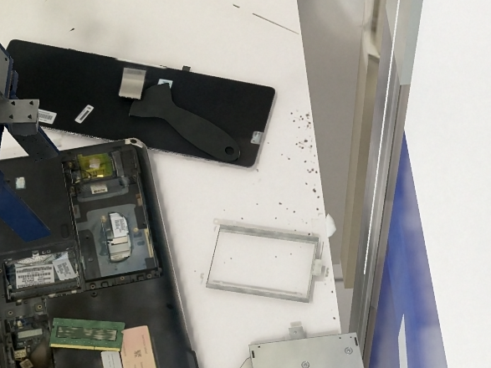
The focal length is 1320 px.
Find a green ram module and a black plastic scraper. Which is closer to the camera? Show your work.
Green ram module: pixel (79, 339), depth ≈ 117.9 cm
Black plastic scraper: pixel (202, 134), depth ≈ 133.2 cm
Depths: 117.9 < 133.2
Answer: green ram module
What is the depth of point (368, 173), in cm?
120.7
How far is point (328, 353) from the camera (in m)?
1.184
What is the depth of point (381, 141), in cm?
110.5
